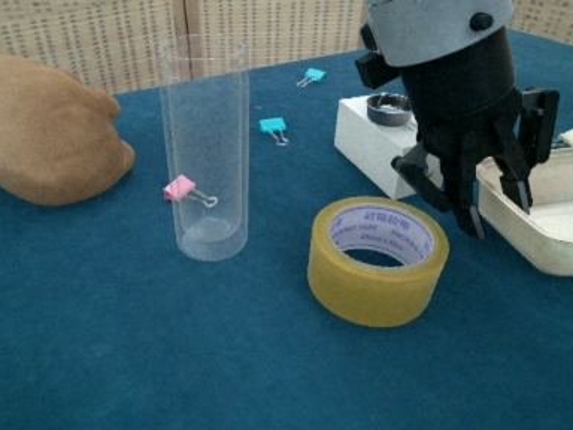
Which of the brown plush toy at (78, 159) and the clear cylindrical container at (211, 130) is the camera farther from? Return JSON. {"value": "brown plush toy"}
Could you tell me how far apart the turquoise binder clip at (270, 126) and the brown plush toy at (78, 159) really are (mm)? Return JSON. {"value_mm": 254}
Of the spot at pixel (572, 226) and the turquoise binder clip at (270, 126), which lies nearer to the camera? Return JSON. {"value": "spot at pixel (572, 226)"}
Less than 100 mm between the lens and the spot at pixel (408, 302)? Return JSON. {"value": false}
